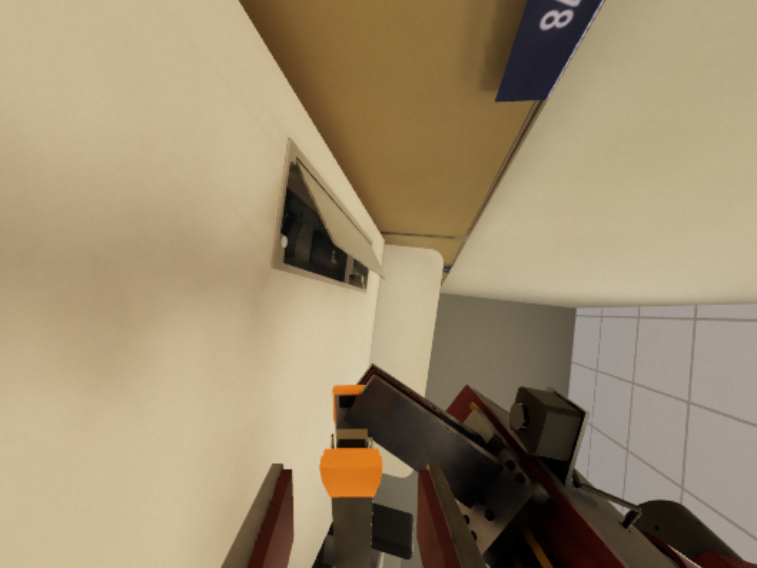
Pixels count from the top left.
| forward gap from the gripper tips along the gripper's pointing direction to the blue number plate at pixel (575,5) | 0.16 m |
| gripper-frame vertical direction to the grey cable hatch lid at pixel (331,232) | up |
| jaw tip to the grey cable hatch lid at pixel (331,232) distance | 0.27 m |
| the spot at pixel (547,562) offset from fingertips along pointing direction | 0.01 m |
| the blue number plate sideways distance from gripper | right by 0.16 m |
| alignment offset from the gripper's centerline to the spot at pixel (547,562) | right by 0.07 m, down by 0.03 m |
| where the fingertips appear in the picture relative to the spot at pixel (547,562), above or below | above |
